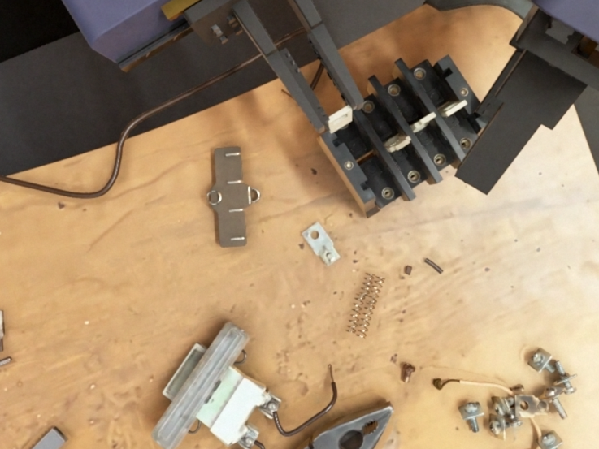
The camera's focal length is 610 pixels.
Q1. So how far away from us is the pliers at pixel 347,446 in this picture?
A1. About 0.364m.

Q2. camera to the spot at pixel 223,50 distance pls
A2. About 0.668m.

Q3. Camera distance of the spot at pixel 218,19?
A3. About 0.263m.

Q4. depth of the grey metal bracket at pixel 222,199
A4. About 0.374m.

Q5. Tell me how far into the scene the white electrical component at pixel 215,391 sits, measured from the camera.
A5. About 0.357m.

